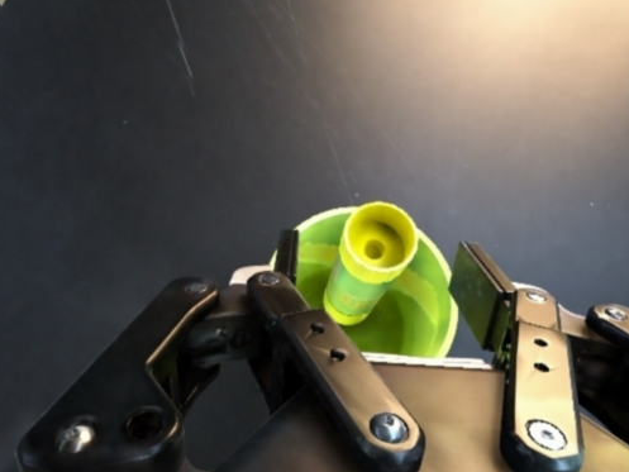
Q1. Between the glue stick @ (354,268) and pixel (444,438), which is at greater depth?
A1. The glue stick @ (354,268)

Q2. For my depth test, please say which of pixel (282,447) and pixel (255,281) is the farther object.
A2. Pixel (255,281)

Q3. Tell me by how much pixel (615,161) is farther from the camera than pixel (352,422).
A3. 27.1 centimetres

Q4. How far back from the lens is pixel (408,466)?
A4. 6.7 centimetres

